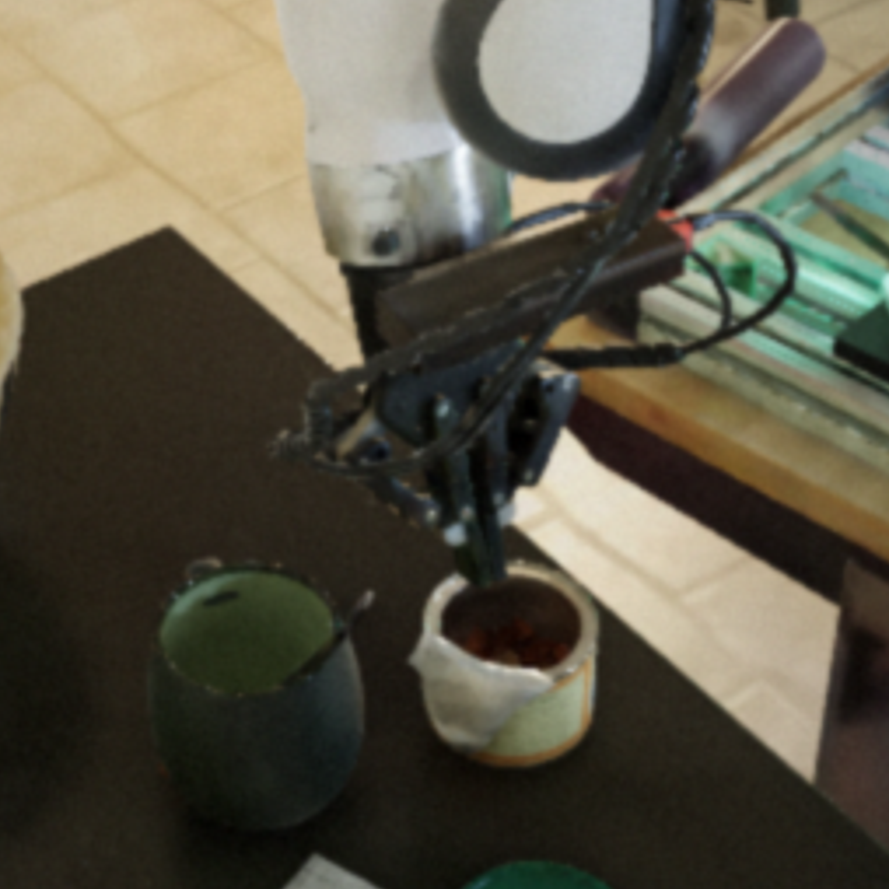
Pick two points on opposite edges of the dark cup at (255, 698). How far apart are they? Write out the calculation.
True size ≈ 12.6 cm
Edge pixels: (255, 563), (255, 828)
Size in the image = 828 - 563 = 265 px
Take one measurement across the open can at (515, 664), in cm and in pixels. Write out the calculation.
True size ≈ 9.0 cm
Edge pixels: (410, 657), (594, 670)
Size in the image = √((594 - 410)² + (670 - 657)²) = 184 px
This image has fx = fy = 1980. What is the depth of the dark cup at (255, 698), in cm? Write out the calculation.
Depth = focal length · true size / size in the image = 1980 · 12.6 / 265 = 94.1 cm
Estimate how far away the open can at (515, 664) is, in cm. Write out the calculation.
Depth = focal length · true size / size in the image = 1980 · 9.0 / 184 = 96.8 cm
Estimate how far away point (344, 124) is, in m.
0.855
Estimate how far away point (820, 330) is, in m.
1.235
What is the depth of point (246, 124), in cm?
287.5
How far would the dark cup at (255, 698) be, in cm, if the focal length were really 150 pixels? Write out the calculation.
Depth = focal length · true size / size in the image = 150 · 12.6 / 265 = 7.1 cm
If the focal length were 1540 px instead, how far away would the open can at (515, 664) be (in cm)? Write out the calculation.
Depth = focal length · true size / size in the image = 1540 · 9.0 / 184 = 75.3 cm
